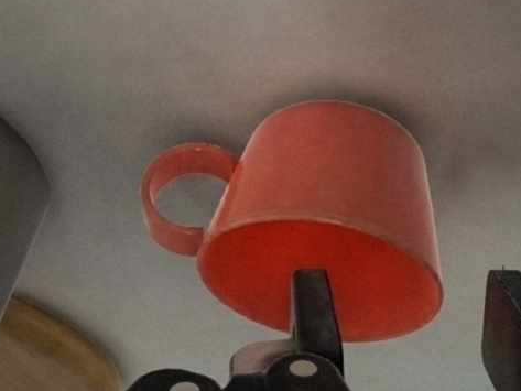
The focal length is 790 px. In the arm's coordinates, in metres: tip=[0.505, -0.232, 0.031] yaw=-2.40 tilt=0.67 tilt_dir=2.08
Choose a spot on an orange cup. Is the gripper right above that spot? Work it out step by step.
Orange cup: at (296, 173)
Spot straight below the gripper: (411, 155)
Error right in the image: about -0.026 m
Error up in the image: about 0.012 m, ignoring height (the point only appears below the landing spot because of the viewpoint)
Image right, in the arm's axes = (cos(yaw), sin(yaw)) = (cos(-2.40), sin(-2.40)) = (-0.737, -0.675)
Image up, in the arm's axes = (-sin(yaw), cos(yaw)) = (0.675, -0.737)
Move = error right * image right + error up * image up = -0.026 * (-0.737, -0.675) + 0.012 * (0.675, -0.737) = (0.027, 0.009) m
Goal = tip + move = (0.505, -0.232) + (0.027, 0.009) = (0.532, -0.223) m
Length of the move = sqrt(0.027^2 + 0.009^2) = 0.028 m
Lined up (within 0.02 m)? 0.028 >= 0.02, so no
